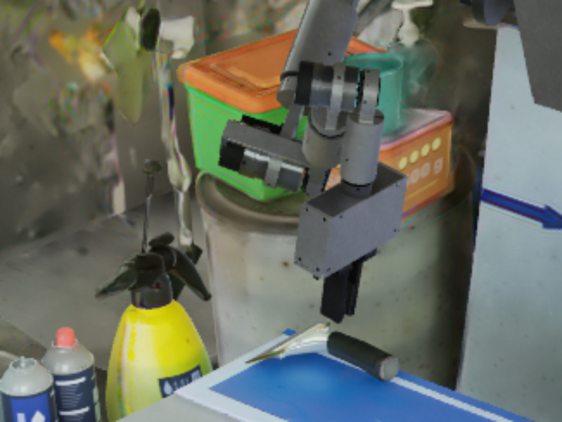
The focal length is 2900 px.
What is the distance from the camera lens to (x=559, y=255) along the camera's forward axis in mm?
4462

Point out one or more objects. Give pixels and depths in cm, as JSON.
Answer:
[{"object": "spray can", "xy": [26, 419], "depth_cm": 350.4}]

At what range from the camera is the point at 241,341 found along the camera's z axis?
15.588 feet

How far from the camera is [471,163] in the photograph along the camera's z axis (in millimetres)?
4773

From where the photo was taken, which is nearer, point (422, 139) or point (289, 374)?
point (289, 374)

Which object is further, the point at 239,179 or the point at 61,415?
the point at 239,179

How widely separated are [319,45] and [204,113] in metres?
1.177

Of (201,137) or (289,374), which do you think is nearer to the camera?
(289,374)

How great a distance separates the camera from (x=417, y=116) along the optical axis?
4620 millimetres

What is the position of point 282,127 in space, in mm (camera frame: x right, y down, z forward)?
(2, -102, 3506)

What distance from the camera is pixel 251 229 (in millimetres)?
4622

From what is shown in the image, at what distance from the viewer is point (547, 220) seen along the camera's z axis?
4473mm

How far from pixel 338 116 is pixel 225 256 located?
4.633 ft

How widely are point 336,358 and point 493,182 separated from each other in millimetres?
1140

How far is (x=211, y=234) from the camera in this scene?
15.527 feet

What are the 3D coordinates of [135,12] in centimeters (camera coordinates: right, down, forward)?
(-24.5, -33.4, 489.2)

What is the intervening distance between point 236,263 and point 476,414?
1411 millimetres

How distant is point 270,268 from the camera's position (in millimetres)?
4641
